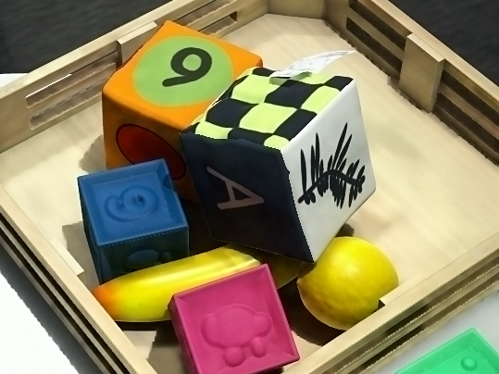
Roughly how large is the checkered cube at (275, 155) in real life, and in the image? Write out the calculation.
Physical span ≈ 11.3 cm
Endpoints: (263, 67), (291, 258)
Span in pixels = √((291 − 263)² + (258 − 67)²) = 193 px
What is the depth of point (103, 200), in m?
0.703
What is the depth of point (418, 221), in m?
0.744
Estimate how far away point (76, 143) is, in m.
0.799
